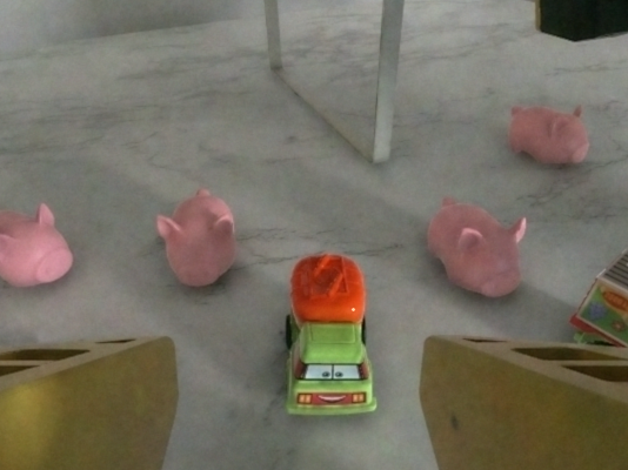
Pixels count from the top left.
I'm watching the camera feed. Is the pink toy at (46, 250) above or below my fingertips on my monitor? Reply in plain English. In the photo, the pink toy at (46, 250) is above the fingertips.
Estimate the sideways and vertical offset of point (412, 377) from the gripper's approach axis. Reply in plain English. The in-plane displacement from the gripper axis to point (412, 377) amounts to 4.1 cm right and 4.6 cm down.
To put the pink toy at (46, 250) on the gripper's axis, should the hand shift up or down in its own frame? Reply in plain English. For pointing at the pink toy at (46, 250), the required vertical shift in gripper coordinates is down.
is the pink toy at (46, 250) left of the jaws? yes
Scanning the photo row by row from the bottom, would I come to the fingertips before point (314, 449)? No.
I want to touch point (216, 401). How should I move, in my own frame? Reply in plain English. 3.0 cm left, 5.2 cm down and 6.1 cm forward, relative to the hand.
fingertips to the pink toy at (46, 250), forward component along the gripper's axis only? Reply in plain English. Approx. 11.6 cm.
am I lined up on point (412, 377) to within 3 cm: no
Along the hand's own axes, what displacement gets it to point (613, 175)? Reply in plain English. The hand-frame displacement from the fingertips to point (613, 175) is 18.5 cm right, 1.1 cm up and 19.4 cm forward.
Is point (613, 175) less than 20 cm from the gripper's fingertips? no
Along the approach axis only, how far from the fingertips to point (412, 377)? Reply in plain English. Looks like 6.8 cm.
